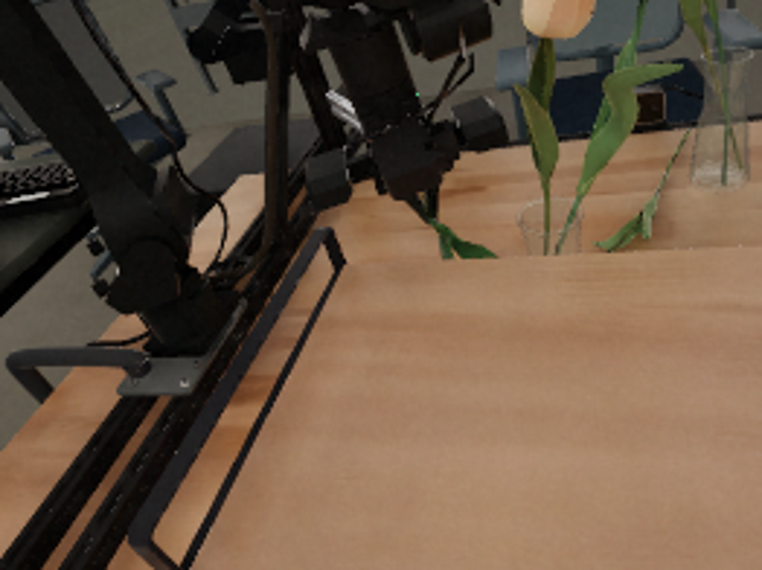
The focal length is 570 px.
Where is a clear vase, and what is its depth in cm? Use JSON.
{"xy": [714, 141], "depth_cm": 57.0}
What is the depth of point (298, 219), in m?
0.707
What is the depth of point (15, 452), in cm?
50.6
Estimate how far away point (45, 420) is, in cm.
53.2
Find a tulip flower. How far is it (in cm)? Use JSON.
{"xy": [690, 7], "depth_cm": 50.1}
